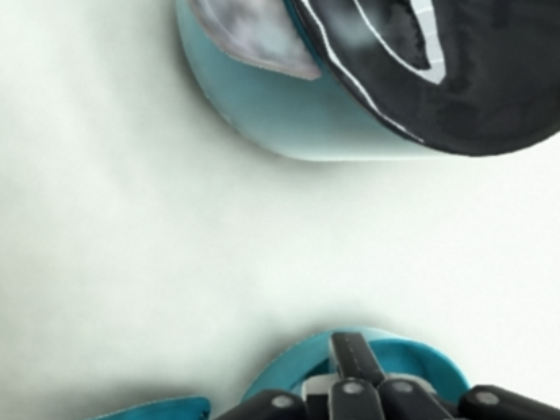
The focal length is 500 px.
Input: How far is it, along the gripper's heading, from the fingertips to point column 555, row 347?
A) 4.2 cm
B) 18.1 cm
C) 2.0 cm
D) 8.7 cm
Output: D) 8.7 cm
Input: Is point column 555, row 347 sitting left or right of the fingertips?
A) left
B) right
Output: B) right
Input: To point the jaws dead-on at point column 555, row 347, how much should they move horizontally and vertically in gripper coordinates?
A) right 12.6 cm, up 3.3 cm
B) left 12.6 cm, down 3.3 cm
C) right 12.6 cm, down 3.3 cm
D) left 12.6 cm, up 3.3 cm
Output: C) right 12.6 cm, down 3.3 cm
